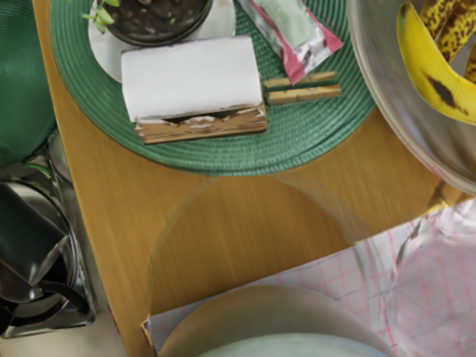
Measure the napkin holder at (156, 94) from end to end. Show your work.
Real size ≈ 11.2 cm
Opposite edges: (124, 97), (261, 83)
Size in the image = √((261 − 124)² + (97 − 83)²) = 138 px
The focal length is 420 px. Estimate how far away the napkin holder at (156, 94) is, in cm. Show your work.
Distance = focal length × real size / size in the image = 420 × 11.2 / 138 = 34.1 cm
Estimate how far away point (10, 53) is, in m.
0.718
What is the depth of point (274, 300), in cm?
30.1
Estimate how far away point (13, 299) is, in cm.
60.0
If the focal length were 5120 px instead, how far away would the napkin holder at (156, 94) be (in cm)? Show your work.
Distance = focal length × real size / size in the image = 5120 × 11.2 / 138 = 415.5 cm
